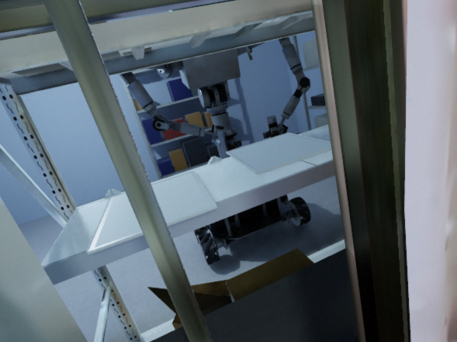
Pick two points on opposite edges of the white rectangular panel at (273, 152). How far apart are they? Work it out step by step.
Actual size ≈ 30.6 cm
Edges: (240, 163), (319, 138)
Size in pixels = √((319 - 240)² + (163 - 138)²) = 83 px
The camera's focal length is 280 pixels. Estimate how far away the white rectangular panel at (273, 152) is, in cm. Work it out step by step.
Depth = focal length · actual size / size in pixels = 280 · 30.6 / 83 = 103.2 cm
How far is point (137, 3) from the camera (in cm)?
37.2
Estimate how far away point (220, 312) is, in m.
0.580
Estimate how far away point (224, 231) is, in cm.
173.6
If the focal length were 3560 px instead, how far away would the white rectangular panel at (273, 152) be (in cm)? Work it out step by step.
Depth = focal length · actual size / size in pixels = 3560 · 30.6 / 83 = 1312.5 cm
